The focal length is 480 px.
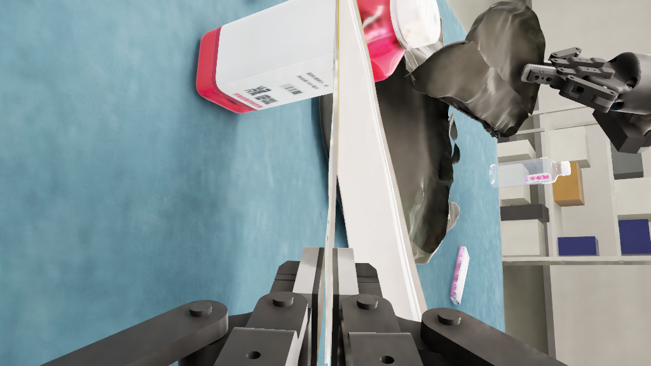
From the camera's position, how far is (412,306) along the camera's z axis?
13.3cm

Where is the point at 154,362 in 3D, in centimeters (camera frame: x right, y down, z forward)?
(-3.3, 3.5, 9.4)

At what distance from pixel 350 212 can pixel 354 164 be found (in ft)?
0.244

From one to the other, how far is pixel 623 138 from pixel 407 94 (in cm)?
30.1

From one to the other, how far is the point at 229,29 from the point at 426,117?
20.02 inches

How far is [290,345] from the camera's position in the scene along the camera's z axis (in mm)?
88

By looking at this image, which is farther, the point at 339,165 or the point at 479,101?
the point at 479,101

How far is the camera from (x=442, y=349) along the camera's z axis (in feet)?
0.336

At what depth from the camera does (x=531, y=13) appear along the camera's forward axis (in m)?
0.559

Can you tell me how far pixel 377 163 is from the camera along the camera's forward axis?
0.159 metres

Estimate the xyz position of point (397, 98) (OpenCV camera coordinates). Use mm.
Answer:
(107, -125, 719)

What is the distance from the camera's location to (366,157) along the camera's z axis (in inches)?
7.35

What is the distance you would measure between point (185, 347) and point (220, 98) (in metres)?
0.308

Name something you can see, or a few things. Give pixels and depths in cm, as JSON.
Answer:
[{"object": "slim box", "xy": [458, 293], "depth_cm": 83.9}, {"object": "clear water bottle", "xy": [516, 178], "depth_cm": 110.6}]

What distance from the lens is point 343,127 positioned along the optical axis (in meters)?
0.273

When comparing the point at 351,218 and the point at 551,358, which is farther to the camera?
the point at 351,218

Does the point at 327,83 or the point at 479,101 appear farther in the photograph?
the point at 479,101

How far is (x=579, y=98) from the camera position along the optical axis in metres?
0.587
